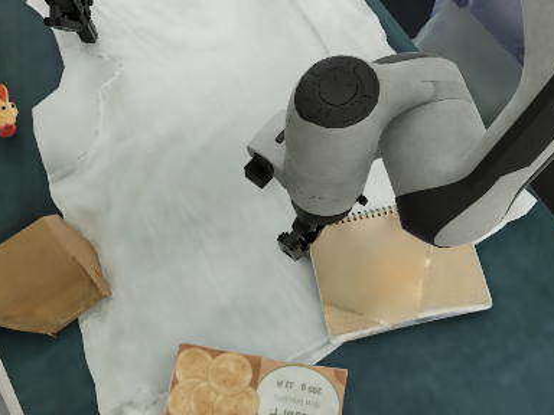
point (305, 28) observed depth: 95.8 cm
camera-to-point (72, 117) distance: 89.9 cm
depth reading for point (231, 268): 81.5 cm
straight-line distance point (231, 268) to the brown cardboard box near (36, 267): 24.1 cm
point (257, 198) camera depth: 85.2 cm
